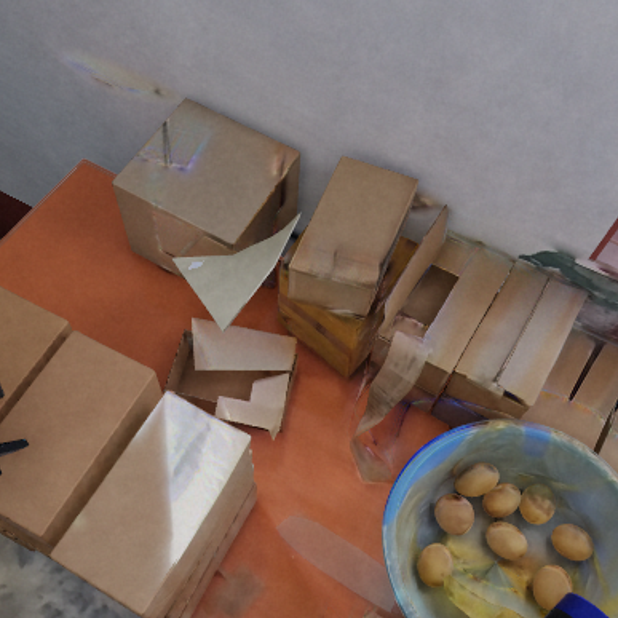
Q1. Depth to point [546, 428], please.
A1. 91.0 centimeters

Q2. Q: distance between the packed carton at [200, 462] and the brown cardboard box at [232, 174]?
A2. 50.2 centimeters

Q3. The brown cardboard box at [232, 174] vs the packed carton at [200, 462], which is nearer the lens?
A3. the packed carton

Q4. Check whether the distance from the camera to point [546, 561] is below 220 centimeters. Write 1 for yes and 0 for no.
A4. 1

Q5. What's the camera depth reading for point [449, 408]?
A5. 98.4 centimeters

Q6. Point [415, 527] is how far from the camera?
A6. 92.1 centimeters

